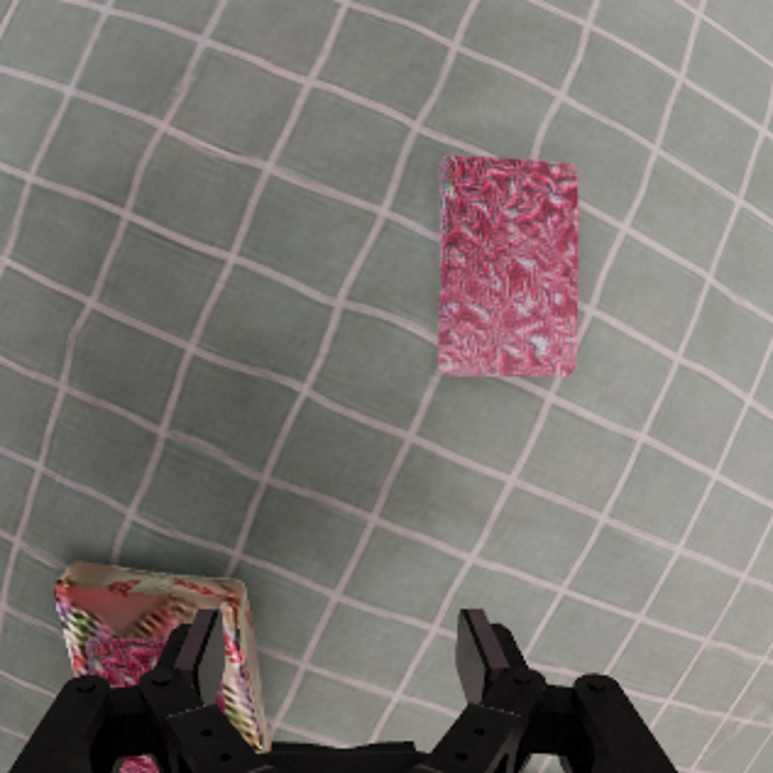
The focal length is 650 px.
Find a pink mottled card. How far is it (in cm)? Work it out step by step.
Pixel: (483, 265)
Opposite edges: (507, 159), (507, 376)
Apparent size = 376 − 159 = 217 px
Real size ≈ 8.6 cm
Depth = focal length × real size / apparent size = 650 × 8.6 / 217 = 25.8 cm
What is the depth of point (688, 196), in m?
0.238
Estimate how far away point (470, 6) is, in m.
0.227
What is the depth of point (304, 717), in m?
0.273
